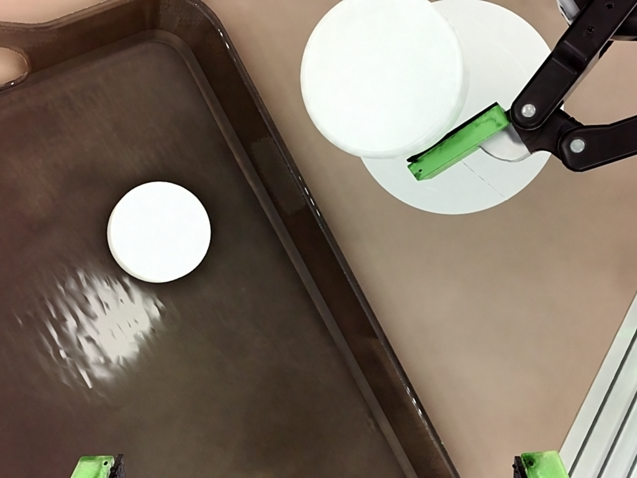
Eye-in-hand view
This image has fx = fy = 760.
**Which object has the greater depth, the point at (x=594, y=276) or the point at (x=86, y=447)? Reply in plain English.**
The point at (x=594, y=276) is farther.

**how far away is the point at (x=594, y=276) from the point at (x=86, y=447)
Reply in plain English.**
Straight line: 0.357 m.

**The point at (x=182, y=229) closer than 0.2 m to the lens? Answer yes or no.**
no

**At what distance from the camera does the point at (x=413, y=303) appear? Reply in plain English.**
The depth is 0.482 m.

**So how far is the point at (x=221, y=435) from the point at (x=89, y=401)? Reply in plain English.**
The distance is about 0.074 m.

